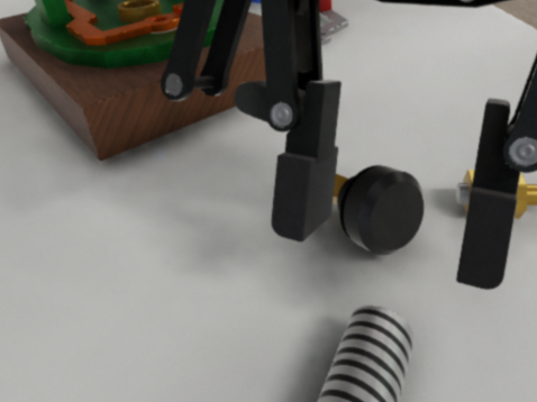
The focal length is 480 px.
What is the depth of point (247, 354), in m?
0.123
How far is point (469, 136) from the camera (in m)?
0.205
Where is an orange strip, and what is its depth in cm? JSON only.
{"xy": [84, 26], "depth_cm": 24.3}
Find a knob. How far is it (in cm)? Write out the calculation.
Location: (388, 220)
Endpoints: (378, 165), (378, 254)
Span in pixels = 254 − 165 = 89 px
Actual span ≈ 2.6 cm
Depth = focal length × actual span ÷ span in pixels = 480 × 2.6 ÷ 89 = 14.0 cm
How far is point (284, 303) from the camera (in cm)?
13.6
